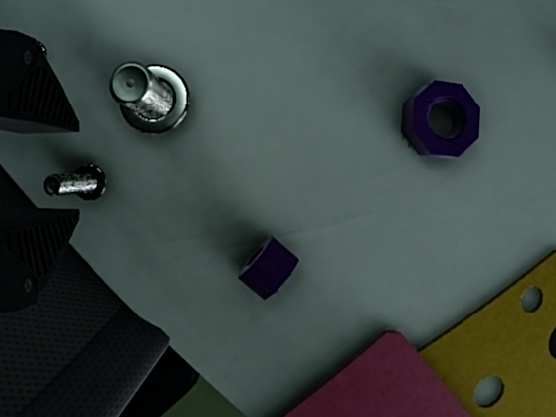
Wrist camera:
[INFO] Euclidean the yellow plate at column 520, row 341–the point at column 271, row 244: 170 mm.
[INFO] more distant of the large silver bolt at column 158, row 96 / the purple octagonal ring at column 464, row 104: The purple octagonal ring.
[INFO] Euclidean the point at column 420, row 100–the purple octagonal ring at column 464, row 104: 26 mm.
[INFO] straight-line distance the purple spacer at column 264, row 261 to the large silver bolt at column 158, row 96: 93 mm.
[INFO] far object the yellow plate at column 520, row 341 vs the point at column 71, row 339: The yellow plate at column 520, row 341.
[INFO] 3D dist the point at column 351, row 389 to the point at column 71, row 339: 154 mm.
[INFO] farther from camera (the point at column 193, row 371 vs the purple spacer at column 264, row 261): The point at column 193, row 371.
